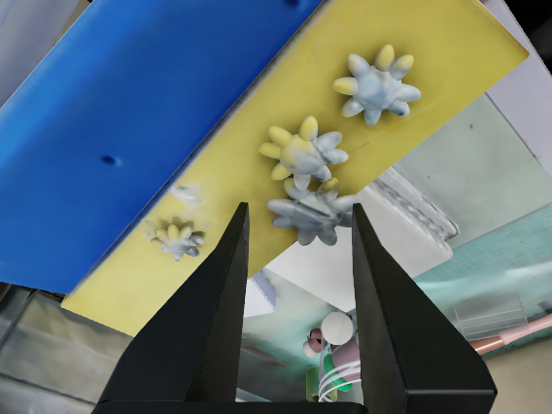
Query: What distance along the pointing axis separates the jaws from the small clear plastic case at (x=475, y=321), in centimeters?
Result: 9.4 centimeters.
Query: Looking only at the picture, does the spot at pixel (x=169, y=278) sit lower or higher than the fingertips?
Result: Lower.
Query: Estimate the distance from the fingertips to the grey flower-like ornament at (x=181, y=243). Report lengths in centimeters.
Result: 5.4 centimeters.
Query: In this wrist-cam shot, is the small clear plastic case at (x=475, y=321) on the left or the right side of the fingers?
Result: Right.
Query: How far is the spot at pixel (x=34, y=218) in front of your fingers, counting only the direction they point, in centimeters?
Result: 1.1 centimeters.
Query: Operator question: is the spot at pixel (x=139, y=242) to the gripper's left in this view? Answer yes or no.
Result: Yes.
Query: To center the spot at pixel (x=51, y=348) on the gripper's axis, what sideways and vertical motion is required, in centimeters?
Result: 15.8 centimeters to the left, 11.8 centimeters down.
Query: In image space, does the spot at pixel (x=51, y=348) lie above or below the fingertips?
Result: Below.
